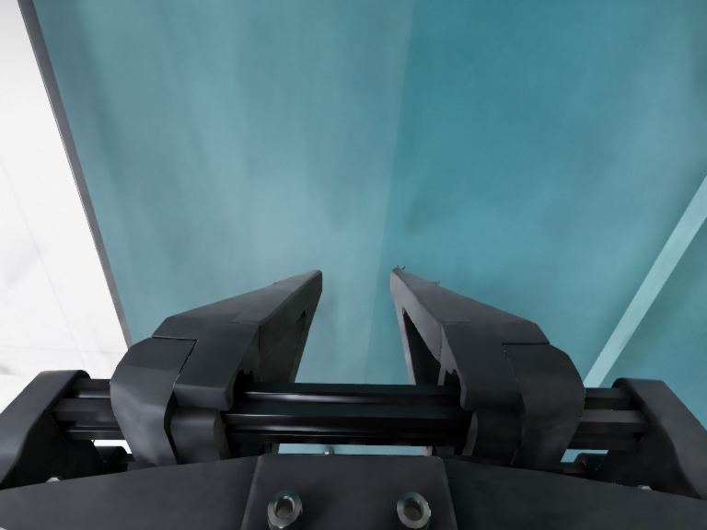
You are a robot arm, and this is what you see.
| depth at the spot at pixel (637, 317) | 21.8 centimeters. |
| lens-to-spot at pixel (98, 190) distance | 17.8 centimeters. |
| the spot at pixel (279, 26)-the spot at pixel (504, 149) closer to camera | The spot at pixel (279, 26). |
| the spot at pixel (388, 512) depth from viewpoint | 4.8 centimeters. |
